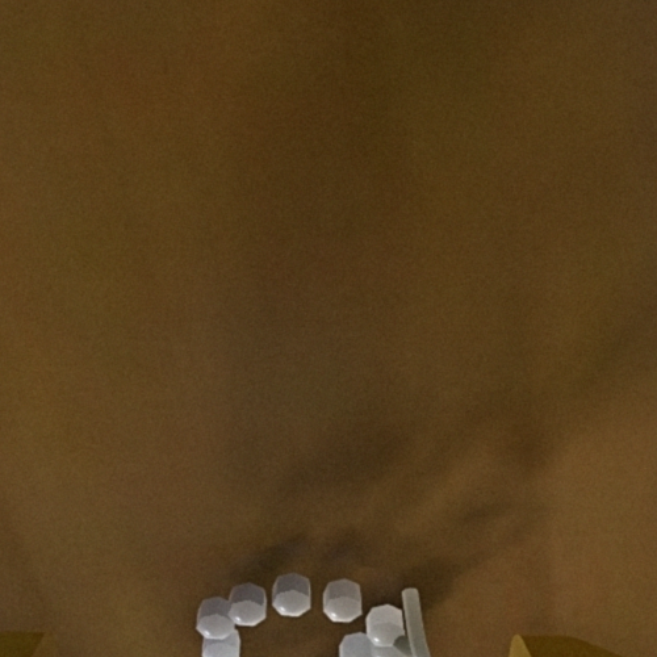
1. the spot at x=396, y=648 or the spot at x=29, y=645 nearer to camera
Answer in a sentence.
It looks like the spot at x=29, y=645 is nearer.
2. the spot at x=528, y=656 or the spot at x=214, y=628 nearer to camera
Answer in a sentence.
It looks like the spot at x=528, y=656 is nearer.
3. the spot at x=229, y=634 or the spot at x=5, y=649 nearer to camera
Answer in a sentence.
It looks like the spot at x=5, y=649 is nearer.
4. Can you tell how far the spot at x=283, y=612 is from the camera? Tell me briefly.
About 11.2 cm from the camera.
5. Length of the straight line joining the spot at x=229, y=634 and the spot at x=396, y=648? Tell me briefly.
Around 1.7 cm, point to point.
